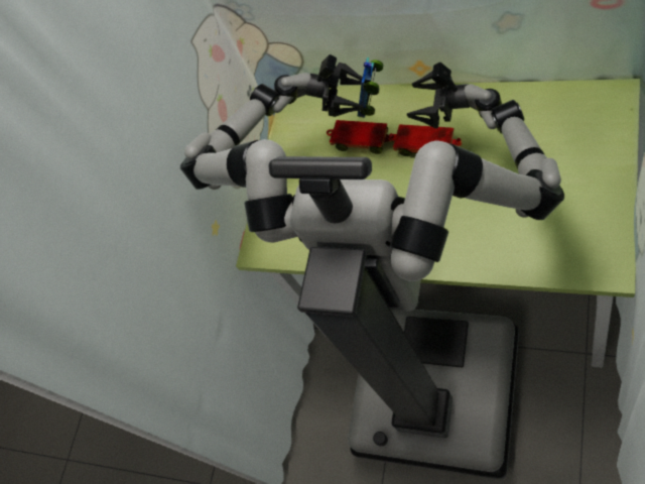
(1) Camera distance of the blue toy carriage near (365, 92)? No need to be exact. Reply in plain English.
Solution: 6 feet, roughly.
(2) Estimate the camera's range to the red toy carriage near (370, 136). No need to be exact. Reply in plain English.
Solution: Estimated at 7 feet.
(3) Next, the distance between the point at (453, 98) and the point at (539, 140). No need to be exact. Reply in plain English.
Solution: The distance is about 1 foot.
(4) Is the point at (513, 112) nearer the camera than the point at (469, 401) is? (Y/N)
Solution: Y
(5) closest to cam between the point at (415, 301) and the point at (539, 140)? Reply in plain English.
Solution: Closer: the point at (415, 301)
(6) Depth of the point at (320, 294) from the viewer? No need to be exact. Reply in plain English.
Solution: I'd estimate 4 feet.
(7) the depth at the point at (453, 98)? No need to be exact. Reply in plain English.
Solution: The point at (453, 98) sits about 6 feet away.
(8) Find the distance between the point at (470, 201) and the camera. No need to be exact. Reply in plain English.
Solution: About 6 feet from the camera.
